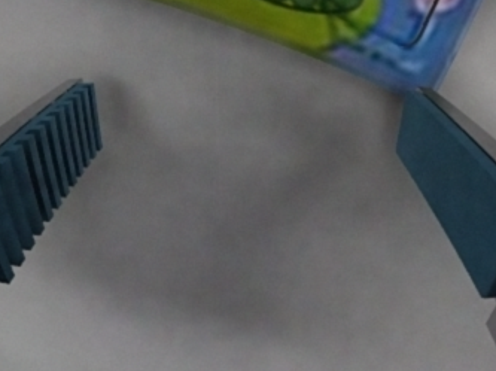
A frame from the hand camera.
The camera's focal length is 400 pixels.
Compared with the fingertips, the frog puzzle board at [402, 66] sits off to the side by 39 millimetres right.
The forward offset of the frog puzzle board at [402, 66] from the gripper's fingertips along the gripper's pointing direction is 14 millimetres.
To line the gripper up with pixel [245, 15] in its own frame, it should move 1 millimetre left and 20 millimetres up.
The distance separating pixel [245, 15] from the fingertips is 25 millimetres.
